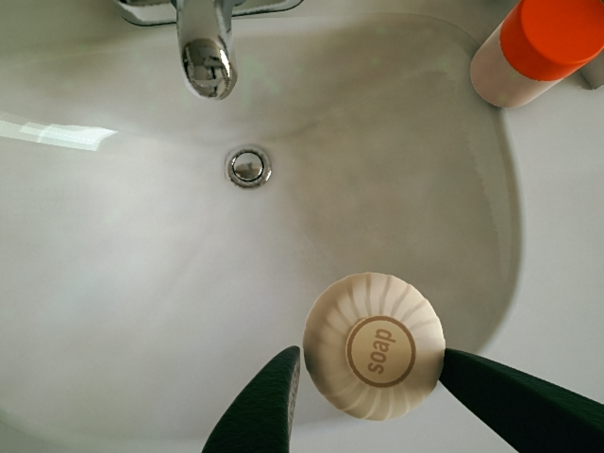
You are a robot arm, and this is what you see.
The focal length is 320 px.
Question: Could you tell me how far apart the jar at <506, 83> and the cream round soap at <399, 343> really are?
Answer: about 19.1 centimeters

Question: In this picture, how far from the camera is the cream round soap at <399, 343>?
Answer: about 12.9 centimeters

Question: Please determine how far apart the spot at pixel <86, 119> and the spot at pixel <238, 439> are.
Answer: about 33.1 centimeters

